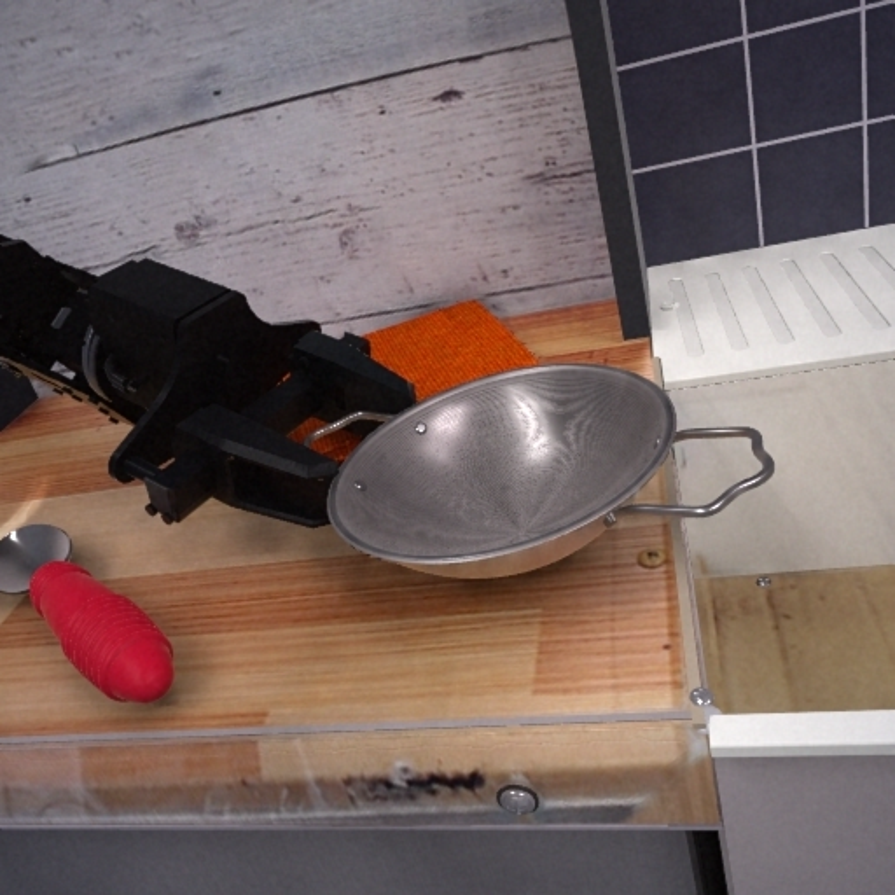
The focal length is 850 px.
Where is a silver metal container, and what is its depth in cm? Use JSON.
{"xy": [544, 434], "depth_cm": 27.5}
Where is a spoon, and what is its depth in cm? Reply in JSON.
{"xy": [81, 617], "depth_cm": 24.0}
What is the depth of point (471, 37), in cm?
35.2
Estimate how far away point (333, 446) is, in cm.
31.6
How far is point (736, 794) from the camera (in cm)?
19.1
